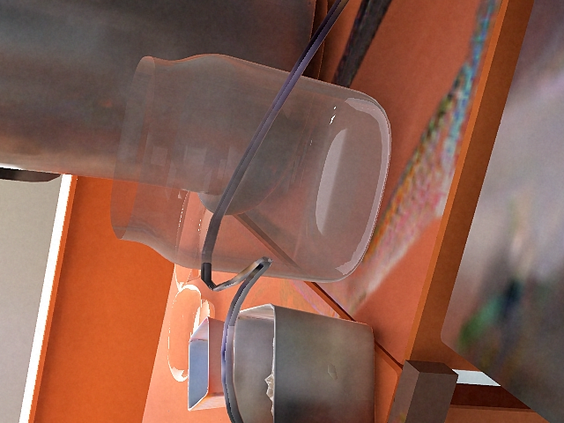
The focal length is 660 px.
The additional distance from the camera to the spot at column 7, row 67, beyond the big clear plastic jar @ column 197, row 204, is 97mm.
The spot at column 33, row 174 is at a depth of 812mm.
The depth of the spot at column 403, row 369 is 441mm.
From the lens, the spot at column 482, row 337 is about 376mm away.
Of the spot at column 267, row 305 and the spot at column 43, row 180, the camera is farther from the spot at column 43, row 180.
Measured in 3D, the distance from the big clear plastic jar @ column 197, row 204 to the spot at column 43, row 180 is 448mm.
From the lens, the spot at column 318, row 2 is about 638mm away.
